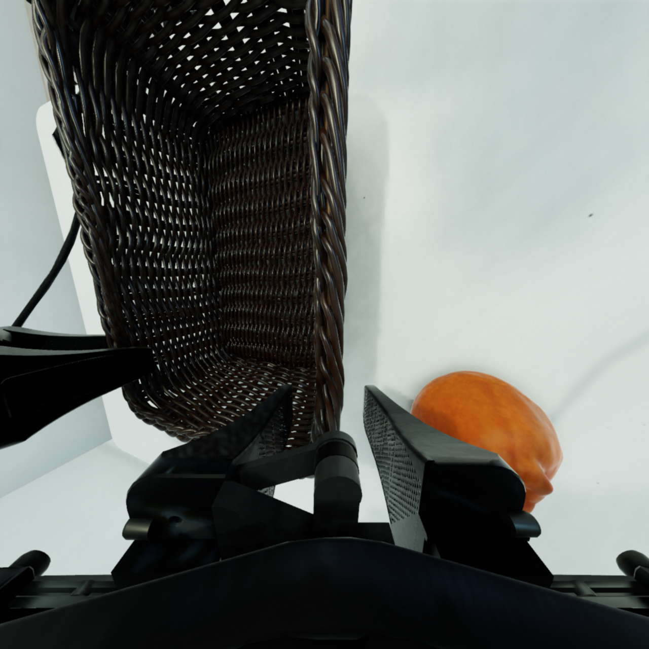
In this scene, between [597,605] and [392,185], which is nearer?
[597,605]

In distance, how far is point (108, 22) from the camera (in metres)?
0.129

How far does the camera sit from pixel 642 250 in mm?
121

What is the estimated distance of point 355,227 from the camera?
17.6 cm

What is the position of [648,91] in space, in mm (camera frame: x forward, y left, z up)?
(110, -177, 128)

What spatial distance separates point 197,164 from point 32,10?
0.095 meters

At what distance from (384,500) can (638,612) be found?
0.223m

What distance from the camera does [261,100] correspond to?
163 millimetres

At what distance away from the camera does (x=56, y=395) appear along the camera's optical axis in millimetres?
129

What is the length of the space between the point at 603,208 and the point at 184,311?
328 mm

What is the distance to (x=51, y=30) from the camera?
0.119m

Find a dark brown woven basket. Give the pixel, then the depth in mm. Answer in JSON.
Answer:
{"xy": [316, 98], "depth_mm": 77}

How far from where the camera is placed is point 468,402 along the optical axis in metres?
0.136

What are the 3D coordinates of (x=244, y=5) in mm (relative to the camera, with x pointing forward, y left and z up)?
(117, 47, 186)

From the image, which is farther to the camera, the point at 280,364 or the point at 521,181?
the point at 280,364

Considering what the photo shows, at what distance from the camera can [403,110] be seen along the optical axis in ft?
0.487

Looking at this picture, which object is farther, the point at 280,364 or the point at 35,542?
the point at 35,542

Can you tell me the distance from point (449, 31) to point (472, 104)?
0.158ft
